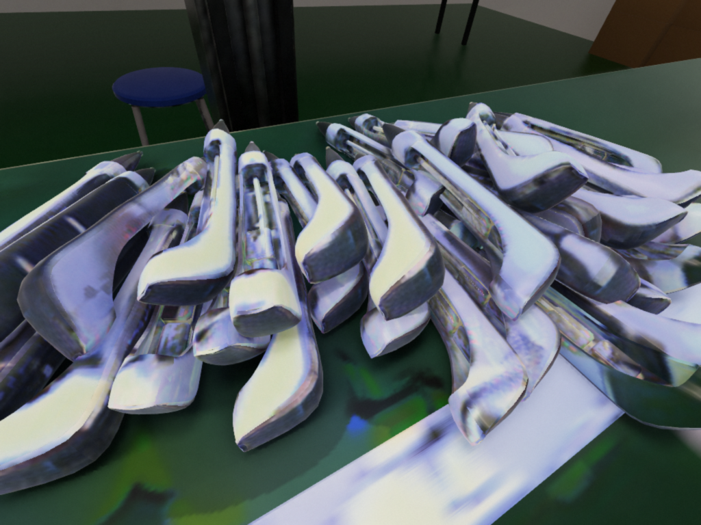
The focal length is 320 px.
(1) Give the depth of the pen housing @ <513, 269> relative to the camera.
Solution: ~154 millimetres
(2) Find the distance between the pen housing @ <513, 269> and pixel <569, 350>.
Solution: ~59 millimetres
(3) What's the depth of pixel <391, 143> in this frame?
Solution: ~243 millimetres
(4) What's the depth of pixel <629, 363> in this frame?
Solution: ~161 millimetres
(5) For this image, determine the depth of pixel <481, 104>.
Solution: ~275 millimetres
